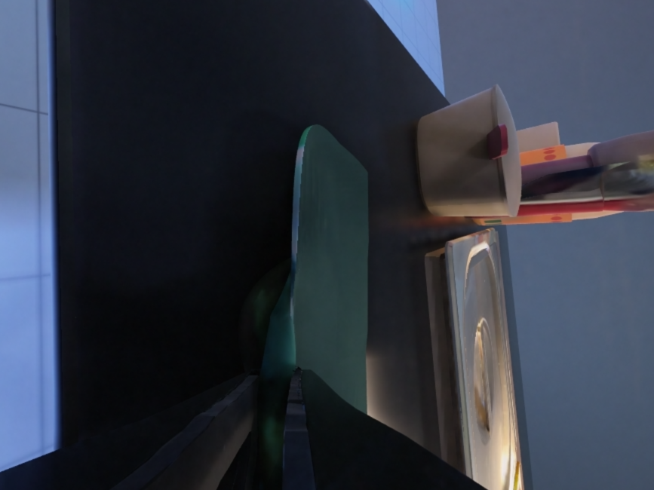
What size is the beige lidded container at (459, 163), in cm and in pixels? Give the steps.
Real span ≈ 9.3 cm
Edges: (451, 104), (465, 216)
Span in pixels = √((465 - 451)² + (216 - 104)²) = 113 px
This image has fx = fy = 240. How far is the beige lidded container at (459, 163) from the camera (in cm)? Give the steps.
Depth = focal length × real span / span in pixels = 240 × 9.3 / 113 = 19.8 cm
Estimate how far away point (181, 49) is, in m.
0.08
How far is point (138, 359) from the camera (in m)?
0.07
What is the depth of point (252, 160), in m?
0.10
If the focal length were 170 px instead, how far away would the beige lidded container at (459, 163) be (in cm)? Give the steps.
Depth = focal length × real span / span in pixels = 170 × 9.3 / 113 = 14.0 cm
